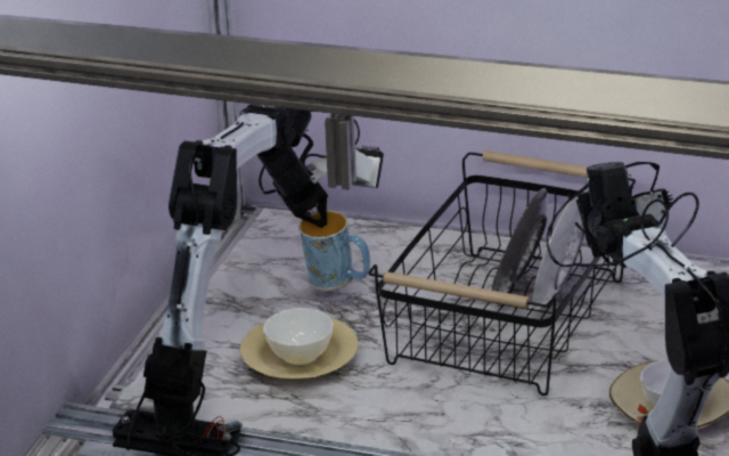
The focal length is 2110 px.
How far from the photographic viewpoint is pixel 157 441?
336.2cm

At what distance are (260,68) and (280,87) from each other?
9.7 cm

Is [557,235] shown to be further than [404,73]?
Yes

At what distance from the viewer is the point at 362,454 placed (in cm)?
333.3

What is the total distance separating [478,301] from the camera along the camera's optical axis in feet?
12.157

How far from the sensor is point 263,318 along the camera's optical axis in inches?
145.20

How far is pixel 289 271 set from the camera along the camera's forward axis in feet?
12.550

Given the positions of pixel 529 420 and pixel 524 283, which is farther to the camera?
pixel 524 283

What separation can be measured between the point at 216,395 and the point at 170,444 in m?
0.160

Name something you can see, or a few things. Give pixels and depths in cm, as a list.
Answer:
- gray plate (532, 225): 359.9 cm
- blue mug (327, 249): 363.2 cm
- black wire dish rack (458, 291): 336.2 cm
- white bowl (295, 341): 357.7 cm

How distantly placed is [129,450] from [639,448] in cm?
82.5

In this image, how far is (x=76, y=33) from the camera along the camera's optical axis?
111.83 inches

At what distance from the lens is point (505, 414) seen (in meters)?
3.398

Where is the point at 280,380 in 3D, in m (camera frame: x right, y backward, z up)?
(-0.139, -3.515, -0.253)

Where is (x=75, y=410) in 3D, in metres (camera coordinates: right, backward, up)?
(-0.474, -3.464, -0.300)

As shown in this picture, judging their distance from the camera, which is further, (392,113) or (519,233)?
(519,233)

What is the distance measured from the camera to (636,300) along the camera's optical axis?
12.091 feet

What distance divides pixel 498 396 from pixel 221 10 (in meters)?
0.934
